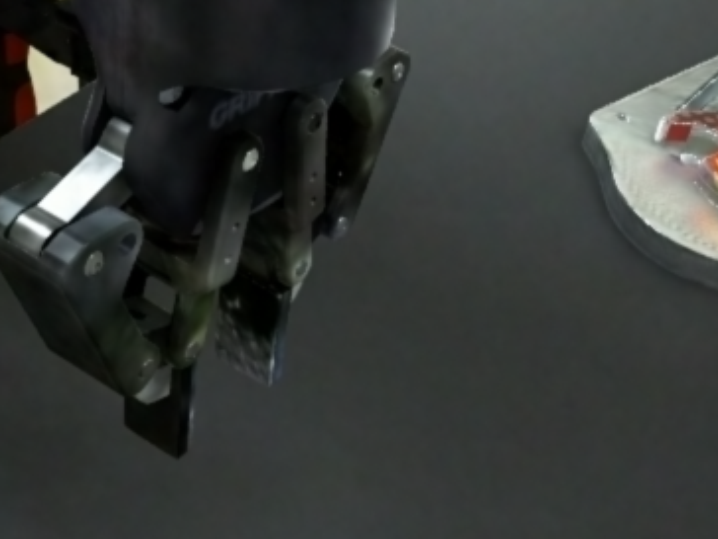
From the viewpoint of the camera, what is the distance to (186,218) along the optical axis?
28.3 centimetres

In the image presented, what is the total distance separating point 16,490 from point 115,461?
0.133ft

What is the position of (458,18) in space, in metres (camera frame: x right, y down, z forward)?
(0.066, -0.167, 0.801)

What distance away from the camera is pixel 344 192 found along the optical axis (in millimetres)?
345

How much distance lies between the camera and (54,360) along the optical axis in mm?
529

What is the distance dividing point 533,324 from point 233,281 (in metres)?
0.26

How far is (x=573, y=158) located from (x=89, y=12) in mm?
474

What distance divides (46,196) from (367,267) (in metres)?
0.35

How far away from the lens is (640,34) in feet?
2.67

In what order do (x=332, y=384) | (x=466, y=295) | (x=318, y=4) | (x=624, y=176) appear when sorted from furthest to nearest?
1. (x=624, y=176)
2. (x=466, y=295)
3. (x=332, y=384)
4. (x=318, y=4)

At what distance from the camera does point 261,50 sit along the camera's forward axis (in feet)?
0.81

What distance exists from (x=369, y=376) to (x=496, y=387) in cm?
5.8

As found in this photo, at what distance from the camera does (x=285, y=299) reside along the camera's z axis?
13.65 inches

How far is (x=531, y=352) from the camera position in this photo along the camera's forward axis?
0.57m

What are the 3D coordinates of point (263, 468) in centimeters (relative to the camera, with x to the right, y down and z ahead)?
(-4.0, 8.3, 49.7)

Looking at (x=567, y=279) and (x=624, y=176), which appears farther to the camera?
(x=624, y=176)

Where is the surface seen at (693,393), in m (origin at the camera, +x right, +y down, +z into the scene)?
(0.157, 0.058, 0.559)

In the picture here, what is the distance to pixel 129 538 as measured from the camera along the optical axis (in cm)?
46.4

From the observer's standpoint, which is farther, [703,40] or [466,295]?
[703,40]

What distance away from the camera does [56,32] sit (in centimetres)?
74.9

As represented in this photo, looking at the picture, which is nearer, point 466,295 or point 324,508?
point 324,508

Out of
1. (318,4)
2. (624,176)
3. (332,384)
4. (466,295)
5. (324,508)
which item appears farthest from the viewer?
(624,176)

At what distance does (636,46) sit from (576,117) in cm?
10.7
